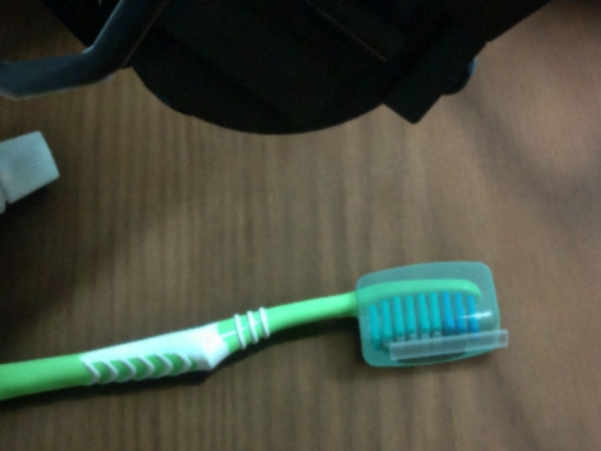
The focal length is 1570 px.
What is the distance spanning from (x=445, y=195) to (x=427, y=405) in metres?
0.072

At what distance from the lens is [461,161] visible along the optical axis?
46.0cm

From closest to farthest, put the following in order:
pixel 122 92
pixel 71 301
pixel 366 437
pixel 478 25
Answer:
pixel 478 25 → pixel 366 437 → pixel 71 301 → pixel 122 92

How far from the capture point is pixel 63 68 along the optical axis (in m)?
0.228

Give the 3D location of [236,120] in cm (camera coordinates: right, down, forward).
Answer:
(-1.0, -1.6, 24.3)

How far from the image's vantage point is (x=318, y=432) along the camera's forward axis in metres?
0.404

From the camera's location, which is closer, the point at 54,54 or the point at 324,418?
the point at 324,418

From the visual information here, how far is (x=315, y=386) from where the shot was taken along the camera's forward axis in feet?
1.356

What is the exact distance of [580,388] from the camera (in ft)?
1.330

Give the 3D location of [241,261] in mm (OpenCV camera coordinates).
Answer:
(-17, 10, 443)

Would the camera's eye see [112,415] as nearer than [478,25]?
No

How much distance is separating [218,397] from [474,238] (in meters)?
0.086

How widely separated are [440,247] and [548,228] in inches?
1.22

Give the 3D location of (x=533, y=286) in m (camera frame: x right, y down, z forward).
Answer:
(0.063, 0.017, 0.428)

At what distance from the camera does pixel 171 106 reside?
0.240 metres

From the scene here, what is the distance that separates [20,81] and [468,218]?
0.737 ft

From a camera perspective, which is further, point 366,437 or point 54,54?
point 54,54

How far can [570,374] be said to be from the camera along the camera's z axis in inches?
16.08

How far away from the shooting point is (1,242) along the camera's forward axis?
0.456 m

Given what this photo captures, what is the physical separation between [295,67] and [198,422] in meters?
0.190

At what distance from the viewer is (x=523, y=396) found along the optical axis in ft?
1.330

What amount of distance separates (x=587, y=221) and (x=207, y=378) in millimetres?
116

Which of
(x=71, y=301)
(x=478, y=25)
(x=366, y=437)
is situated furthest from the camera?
(x=71, y=301)
